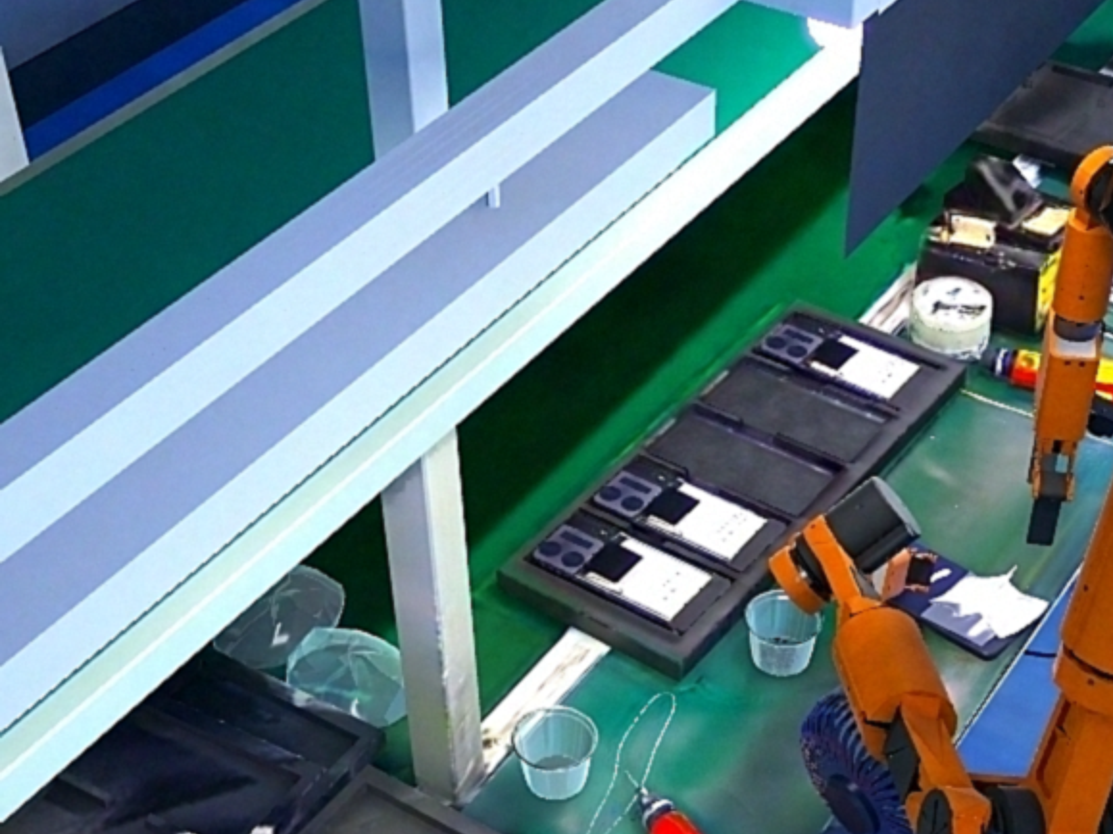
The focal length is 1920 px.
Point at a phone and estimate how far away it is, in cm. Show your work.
Position in the image: (827, 356)
Edge pixels: (772, 334), (916, 391)
Size in the image = sqrt((916 - 772)^2 + (391 - 334)^2) = 155 px
Physical size: about 16.0 cm
Distance = focal length * physical size / size in the image = 1920 * 16.0 / 155 = 198.2 cm
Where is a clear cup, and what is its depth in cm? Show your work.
Position in the image: (766, 615)
Edge pixels: (744, 619), (812, 646)
Size in the image = sqrt((812 - 744)^2 + (646 - 619)^2) = 73 px
Physical size: about 6.1 cm
Distance = focal length * physical size / size in the image = 1920 * 6.1 / 73 = 160.4 cm
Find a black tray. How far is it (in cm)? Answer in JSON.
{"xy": [758, 448], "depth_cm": 180.0}
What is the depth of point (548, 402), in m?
1.888
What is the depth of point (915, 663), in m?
1.198
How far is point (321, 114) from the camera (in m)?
1.461
